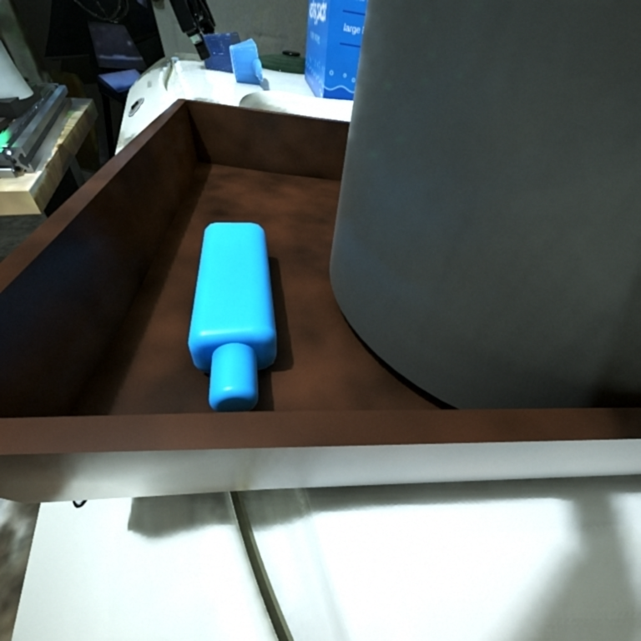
Of the surface at (70, 628) and the light blue scoop at (242, 73), the one with the larger depth is the light blue scoop at (242, 73).
From where the picture was taken, the surface at (88, 186) is about thirteen centimetres away.
The depth gap between the surface at (154, 419) and the farther surface at (233, 134) is twenty centimetres.
The camera sees the surface at (386, 603) at a depth of nine centimetres.
Comparing the surface at (601, 517) and the surface at (285, 242), the more distant object is the surface at (285, 242).
